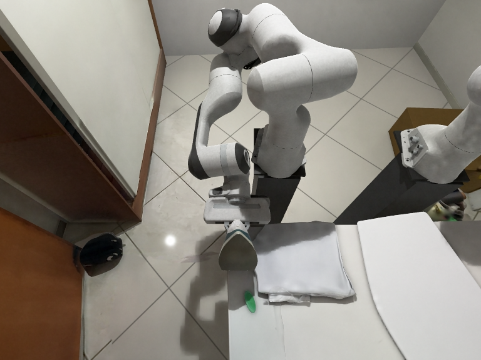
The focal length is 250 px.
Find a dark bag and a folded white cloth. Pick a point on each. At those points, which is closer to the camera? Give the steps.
Dark bag: pixel (107, 255), depth ≈ 159.3 cm
Folded white cloth: pixel (300, 250), depth ≈ 78.2 cm
Compare the depths: 78.2 < 159.3
Closer: folded white cloth
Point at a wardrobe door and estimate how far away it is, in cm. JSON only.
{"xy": [79, 51], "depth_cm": 110.0}
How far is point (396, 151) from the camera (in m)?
2.01
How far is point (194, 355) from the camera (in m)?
1.44
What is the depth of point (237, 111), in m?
2.35
